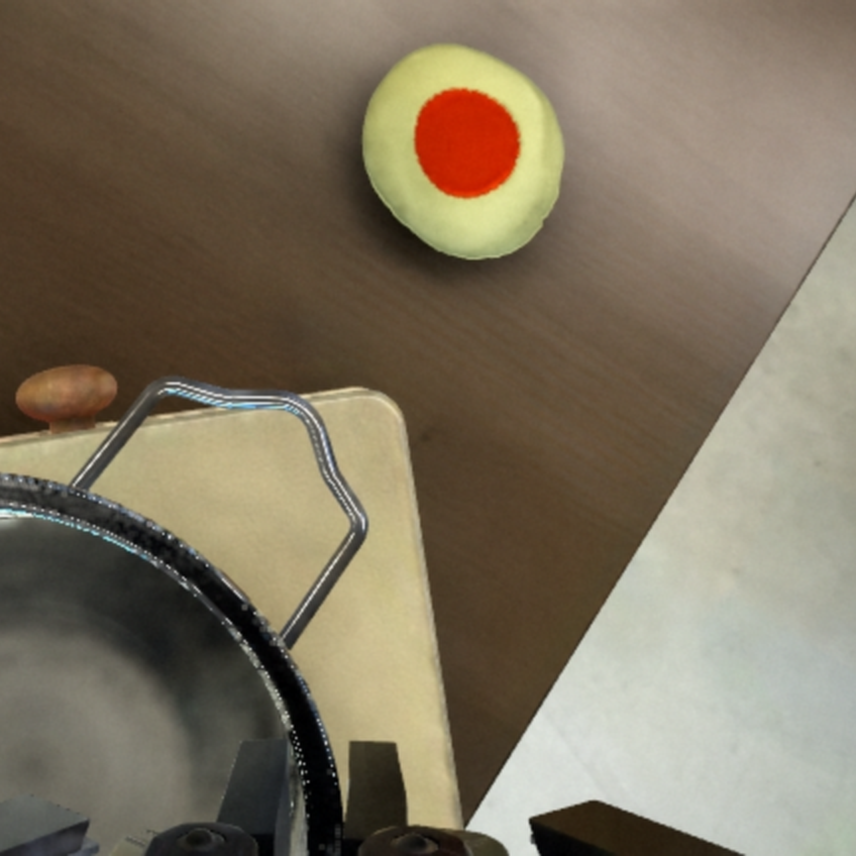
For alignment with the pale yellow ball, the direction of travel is right.
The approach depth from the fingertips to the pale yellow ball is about 5 inches.
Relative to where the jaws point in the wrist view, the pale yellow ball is 5 inches up.
